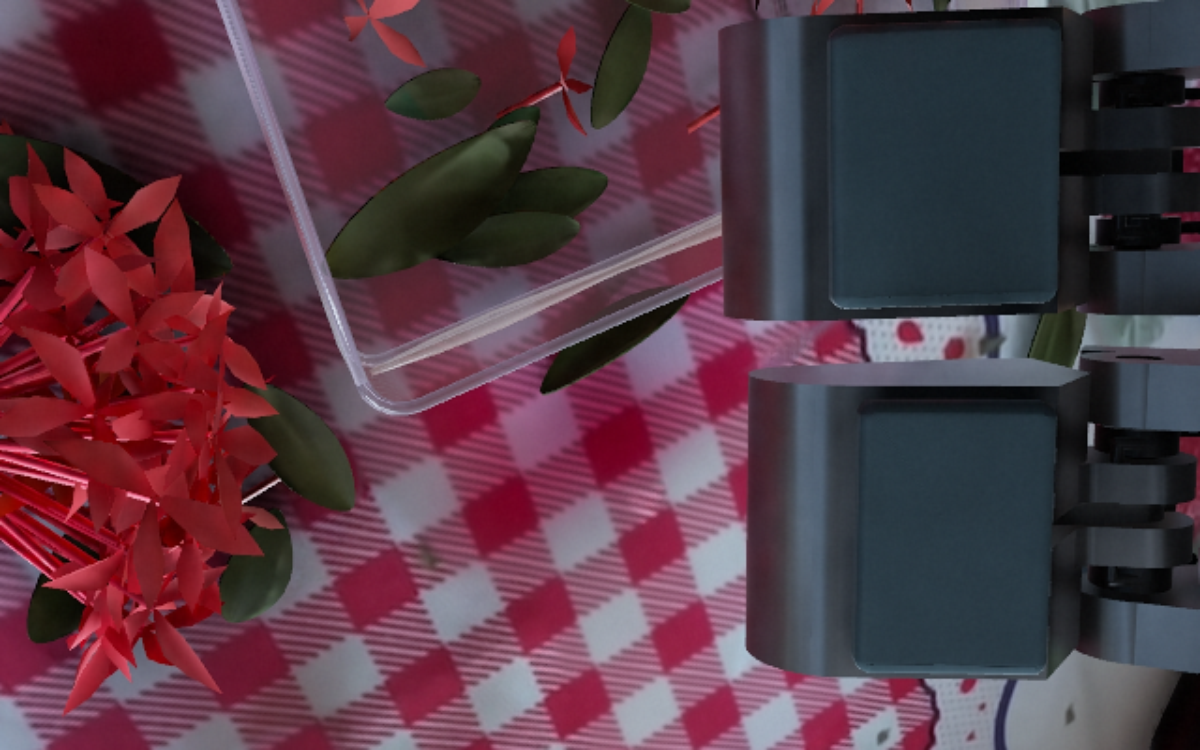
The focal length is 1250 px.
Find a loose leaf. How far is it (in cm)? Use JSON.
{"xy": [443, 90], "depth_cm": 16.0}
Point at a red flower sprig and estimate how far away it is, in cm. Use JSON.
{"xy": [115, 475], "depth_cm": 12.9}
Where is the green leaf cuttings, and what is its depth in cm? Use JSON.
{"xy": [447, 209], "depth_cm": 15.8}
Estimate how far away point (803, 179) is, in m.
0.100
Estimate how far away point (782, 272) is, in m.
0.102
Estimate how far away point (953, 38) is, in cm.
9.6
